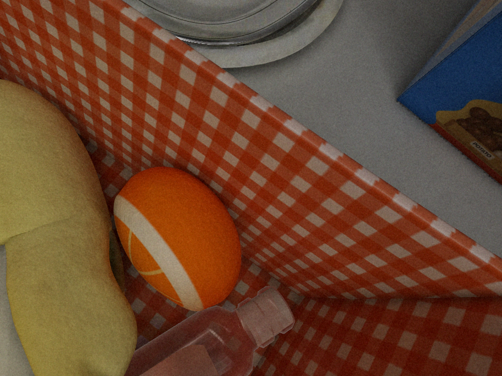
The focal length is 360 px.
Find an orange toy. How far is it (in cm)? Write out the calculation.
Pixel: (160, 205)
Endpoints: (134, 175), (225, 298)
Apparent span = √((225 - 134)² + (298 - 175)²) = 153 px
Real span ≈ 5.2 cm
Depth = focal length × real span / apparent span = 360 × 5.2 / 153 = 12.2 cm
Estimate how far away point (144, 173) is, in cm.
12.6
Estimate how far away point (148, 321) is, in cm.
15.7
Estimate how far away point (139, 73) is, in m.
0.111
